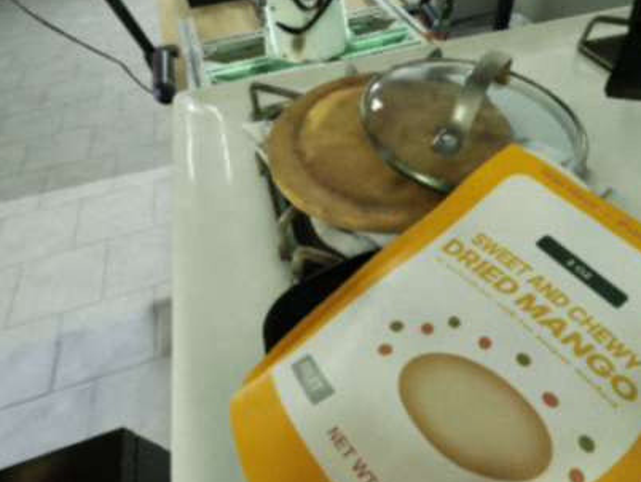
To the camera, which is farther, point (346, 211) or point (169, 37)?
point (169, 37)

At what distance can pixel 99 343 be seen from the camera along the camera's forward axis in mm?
1372

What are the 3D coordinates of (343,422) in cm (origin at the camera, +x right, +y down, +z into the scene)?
(0.8, 5.8, 11.9)

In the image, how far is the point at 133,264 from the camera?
158.7 centimetres

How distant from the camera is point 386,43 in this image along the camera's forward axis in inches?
32.75

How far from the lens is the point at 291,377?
0.137 m

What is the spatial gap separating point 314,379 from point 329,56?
74.4cm

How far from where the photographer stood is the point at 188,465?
0.192 m

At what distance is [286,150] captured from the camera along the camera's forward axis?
0.284 m

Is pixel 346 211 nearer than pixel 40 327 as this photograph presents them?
Yes

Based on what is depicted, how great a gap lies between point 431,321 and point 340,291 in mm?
46

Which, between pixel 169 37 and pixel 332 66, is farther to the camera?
pixel 169 37

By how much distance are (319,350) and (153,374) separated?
1277 millimetres

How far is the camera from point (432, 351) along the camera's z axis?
140 mm

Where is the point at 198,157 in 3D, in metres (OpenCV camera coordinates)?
(-0.103, -0.072, 0.366)

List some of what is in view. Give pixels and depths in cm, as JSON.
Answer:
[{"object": "grate", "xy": [286, 256], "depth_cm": 27.9}]

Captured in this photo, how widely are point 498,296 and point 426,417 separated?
0.066m

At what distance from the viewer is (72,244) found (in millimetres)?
1709
